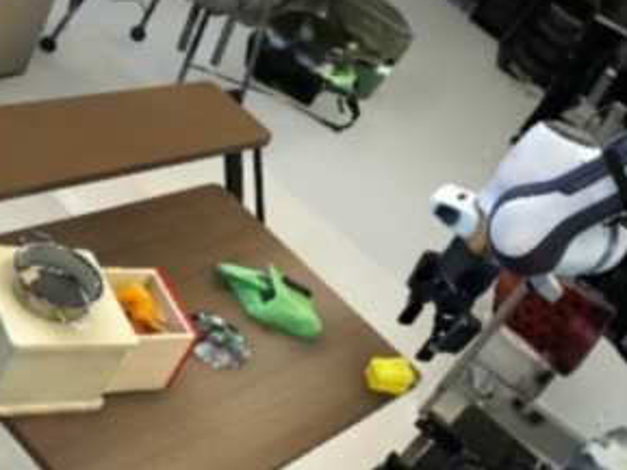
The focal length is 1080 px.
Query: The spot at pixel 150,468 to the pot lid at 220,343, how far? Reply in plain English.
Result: Somewhere around 0.26 meters.
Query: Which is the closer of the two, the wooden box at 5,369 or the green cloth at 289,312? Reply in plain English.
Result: Should be the wooden box.
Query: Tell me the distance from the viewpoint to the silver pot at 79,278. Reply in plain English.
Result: Its depth is about 1.16 meters.
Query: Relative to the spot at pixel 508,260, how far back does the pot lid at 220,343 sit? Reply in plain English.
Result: 0.19 meters more distance.
